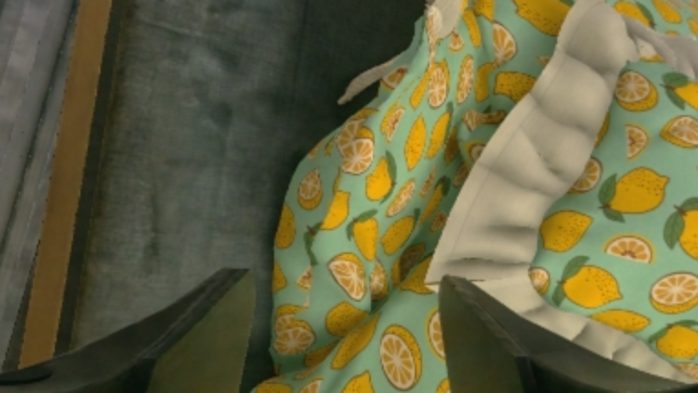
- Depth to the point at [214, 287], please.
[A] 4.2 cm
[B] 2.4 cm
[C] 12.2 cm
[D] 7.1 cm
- [C] 12.2 cm
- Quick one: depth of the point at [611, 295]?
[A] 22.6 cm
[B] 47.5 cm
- [A] 22.6 cm
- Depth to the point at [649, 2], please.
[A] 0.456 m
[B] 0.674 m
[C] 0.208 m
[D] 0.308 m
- [D] 0.308 m
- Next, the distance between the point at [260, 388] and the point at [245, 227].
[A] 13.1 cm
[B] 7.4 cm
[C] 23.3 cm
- [B] 7.4 cm
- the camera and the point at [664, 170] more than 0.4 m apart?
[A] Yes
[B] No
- [B] No
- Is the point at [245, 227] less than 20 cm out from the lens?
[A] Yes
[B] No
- [B] No
